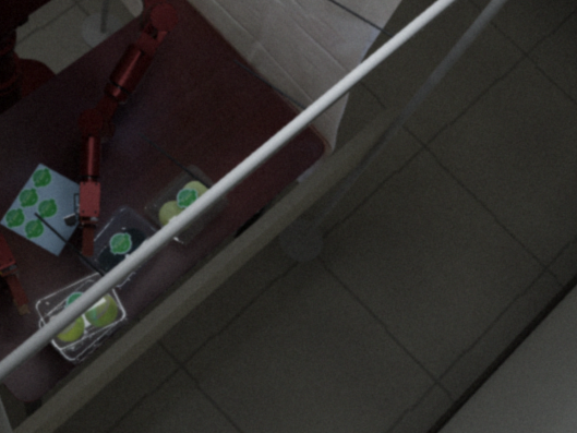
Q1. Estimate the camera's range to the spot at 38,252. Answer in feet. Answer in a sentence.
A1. The spot at 38,252 sits 6.7 ft from the camera.

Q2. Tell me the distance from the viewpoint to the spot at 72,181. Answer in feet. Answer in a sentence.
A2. Looking through the camera, the spot at 72,181 is about 7.0 ft away.

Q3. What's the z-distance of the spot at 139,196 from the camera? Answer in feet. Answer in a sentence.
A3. In camera coordinates, the spot at 139,196 has a depth of 7.1 ft.

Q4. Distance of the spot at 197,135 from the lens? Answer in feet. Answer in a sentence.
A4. The z-distance from the camera to the spot at 197,135 is 7.4 ft.

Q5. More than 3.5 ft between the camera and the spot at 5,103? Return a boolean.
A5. True

